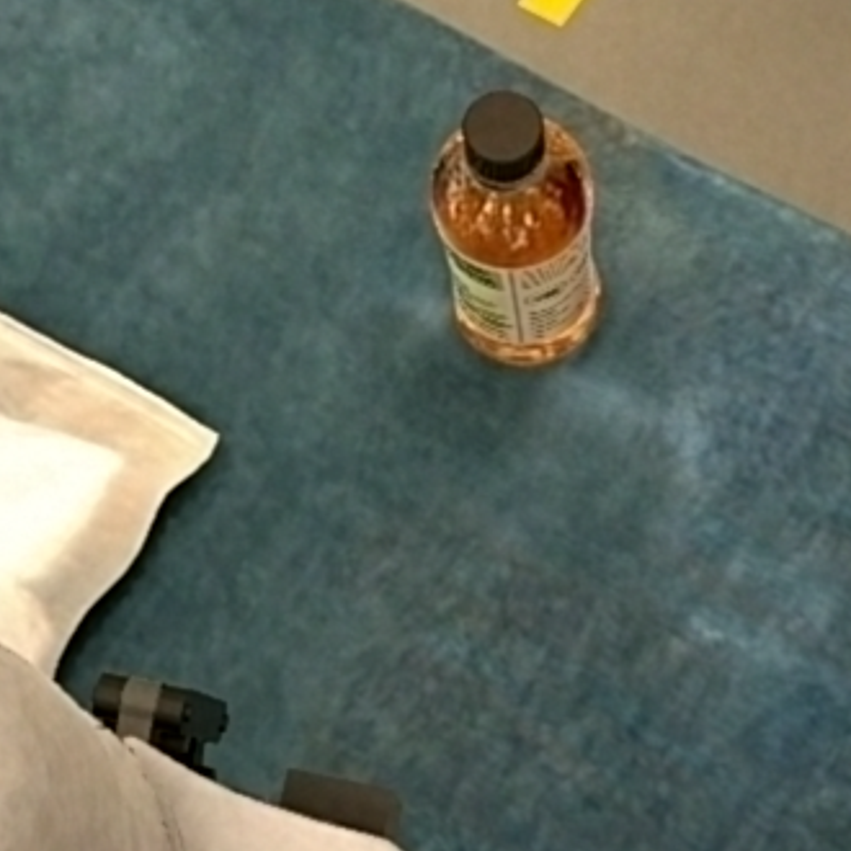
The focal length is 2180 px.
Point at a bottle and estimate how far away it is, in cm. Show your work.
Position in the image: (509, 313)
Edges: (446, 252), (590, 235)
Size in the image = √((590 - 446)² + (252 - 235)²) = 145 px
Actual size ≈ 5.8 cm
Distance = focal length · actual size / size in the image = 2180 · 5.8 / 145 = 87.2 cm
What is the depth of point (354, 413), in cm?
98.5
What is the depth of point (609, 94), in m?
1.86
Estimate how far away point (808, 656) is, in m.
0.92
